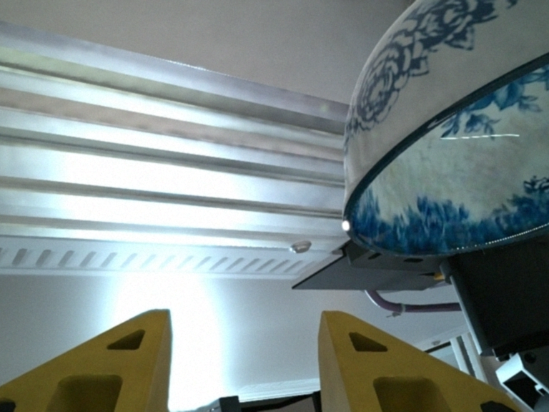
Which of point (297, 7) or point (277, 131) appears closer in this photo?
point (297, 7)

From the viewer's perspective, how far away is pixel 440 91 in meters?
0.118

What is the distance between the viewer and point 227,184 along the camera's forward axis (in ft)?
0.821

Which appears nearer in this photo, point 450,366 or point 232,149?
point 450,366

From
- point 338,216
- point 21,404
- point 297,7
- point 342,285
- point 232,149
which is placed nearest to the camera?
point 21,404

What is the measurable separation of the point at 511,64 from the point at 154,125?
0.418 ft

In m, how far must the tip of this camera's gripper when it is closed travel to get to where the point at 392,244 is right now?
0.079

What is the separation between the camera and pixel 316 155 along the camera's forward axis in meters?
0.247

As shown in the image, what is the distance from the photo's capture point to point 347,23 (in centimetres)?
17.8

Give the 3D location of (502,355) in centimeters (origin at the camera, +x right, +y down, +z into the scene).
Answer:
(13.1, 8.6, 34.3)

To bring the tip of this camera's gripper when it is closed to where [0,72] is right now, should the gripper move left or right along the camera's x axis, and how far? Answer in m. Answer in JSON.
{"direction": "left", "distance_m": 0.076}

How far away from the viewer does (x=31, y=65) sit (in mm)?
178

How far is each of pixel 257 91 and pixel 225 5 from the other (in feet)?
0.164

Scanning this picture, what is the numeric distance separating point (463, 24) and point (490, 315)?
25.6cm

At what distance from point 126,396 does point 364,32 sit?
13.6 centimetres

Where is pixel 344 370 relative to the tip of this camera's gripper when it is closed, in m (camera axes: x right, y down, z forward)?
(0.018, 0.005, -0.024)

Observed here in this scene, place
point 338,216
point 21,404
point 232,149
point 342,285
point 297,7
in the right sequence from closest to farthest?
1. point 21,404
2. point 297,7
3. point 232,149
4. point 338,216
5. point 342,285

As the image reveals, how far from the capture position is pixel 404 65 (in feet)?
0.427

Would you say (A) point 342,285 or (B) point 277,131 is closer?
(B) point 277,131

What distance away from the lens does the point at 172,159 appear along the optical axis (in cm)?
23.1

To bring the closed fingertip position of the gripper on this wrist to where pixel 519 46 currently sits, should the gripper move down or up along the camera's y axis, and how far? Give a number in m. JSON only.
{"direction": "up", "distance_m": 0.052}

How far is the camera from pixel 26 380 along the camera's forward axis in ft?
0.304

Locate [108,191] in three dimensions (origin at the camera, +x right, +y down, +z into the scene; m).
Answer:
(-0.070, -0.006, 0.242)

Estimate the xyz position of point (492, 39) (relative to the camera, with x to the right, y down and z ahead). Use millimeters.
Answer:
(42, -32, 115)

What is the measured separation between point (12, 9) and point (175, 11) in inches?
1.65

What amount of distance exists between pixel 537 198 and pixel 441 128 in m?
0.041

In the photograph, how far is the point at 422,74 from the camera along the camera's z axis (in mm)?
125
